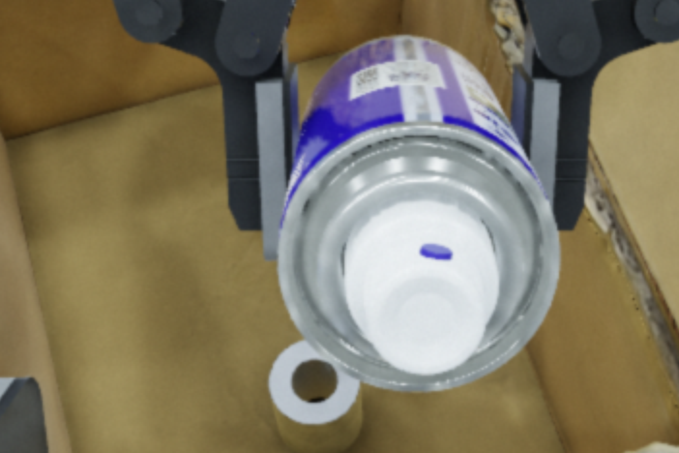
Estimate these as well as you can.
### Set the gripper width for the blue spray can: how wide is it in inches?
1.7 inches

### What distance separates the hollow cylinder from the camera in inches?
20.7 inches

